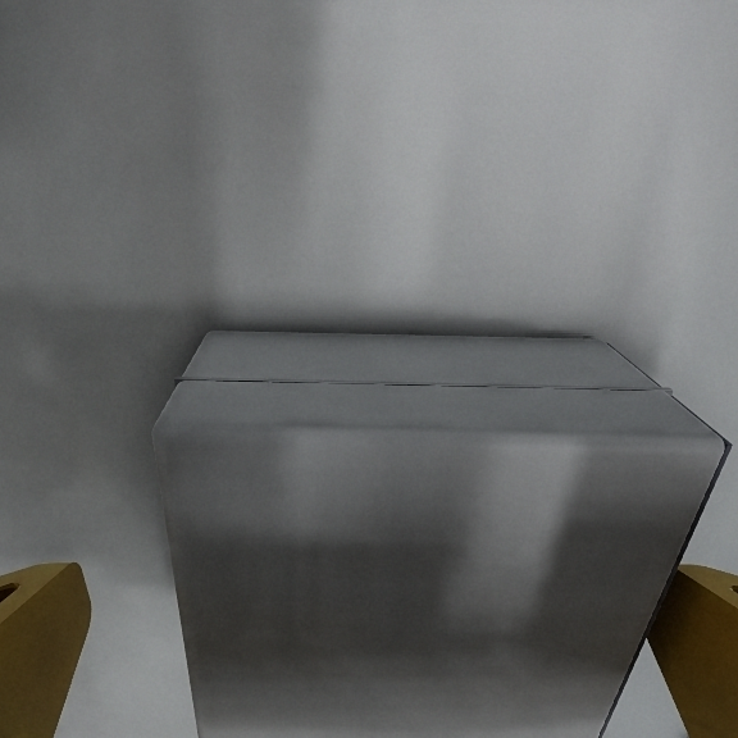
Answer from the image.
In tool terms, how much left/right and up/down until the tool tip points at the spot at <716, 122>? Right: 0.053 m, up: 0.069 m
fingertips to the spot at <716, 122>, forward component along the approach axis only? 0.027 m
